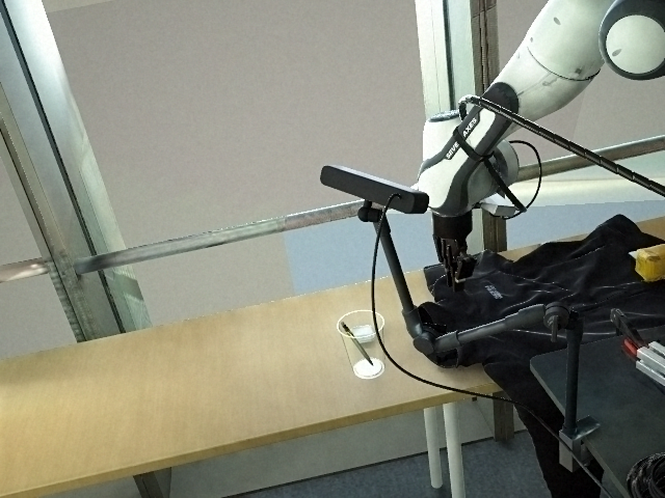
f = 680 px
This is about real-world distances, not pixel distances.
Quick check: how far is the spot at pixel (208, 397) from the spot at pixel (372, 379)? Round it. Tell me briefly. Close to 0.3 m.
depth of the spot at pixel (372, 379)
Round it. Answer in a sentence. I'd say 1.4 m.
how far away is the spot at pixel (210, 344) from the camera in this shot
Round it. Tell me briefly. 1.6 m or so.
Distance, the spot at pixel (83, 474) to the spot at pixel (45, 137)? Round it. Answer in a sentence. My estimate is 0.8 m.
